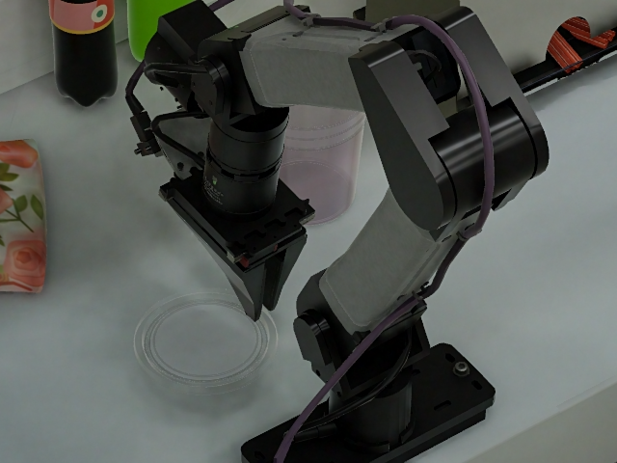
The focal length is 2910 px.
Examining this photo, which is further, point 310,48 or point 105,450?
point 105,450

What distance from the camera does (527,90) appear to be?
2.527 metres

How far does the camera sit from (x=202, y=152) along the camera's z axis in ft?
7.446

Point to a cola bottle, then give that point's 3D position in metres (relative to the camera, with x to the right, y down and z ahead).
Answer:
[89,38], at (-0.185, -0.163, 2.465)

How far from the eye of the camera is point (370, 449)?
7.224 feet

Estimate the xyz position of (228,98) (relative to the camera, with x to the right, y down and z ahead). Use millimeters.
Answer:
(-58, -96, 2112)

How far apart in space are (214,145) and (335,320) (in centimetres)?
16.8

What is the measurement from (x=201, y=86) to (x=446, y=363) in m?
0.320

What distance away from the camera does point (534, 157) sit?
1.931 m

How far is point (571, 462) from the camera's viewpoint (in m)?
2.331

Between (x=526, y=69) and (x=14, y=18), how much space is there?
445 millimetres

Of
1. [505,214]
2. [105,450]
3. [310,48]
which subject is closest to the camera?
[310,48]

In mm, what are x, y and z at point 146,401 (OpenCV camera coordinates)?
(-127, 133, 2279)

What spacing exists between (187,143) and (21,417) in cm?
24.9

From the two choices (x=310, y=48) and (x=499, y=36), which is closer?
(x=310, y=48)

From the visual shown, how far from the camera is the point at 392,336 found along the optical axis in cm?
216.6

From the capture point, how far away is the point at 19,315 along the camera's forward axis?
2.345m

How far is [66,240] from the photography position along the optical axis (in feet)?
7.899
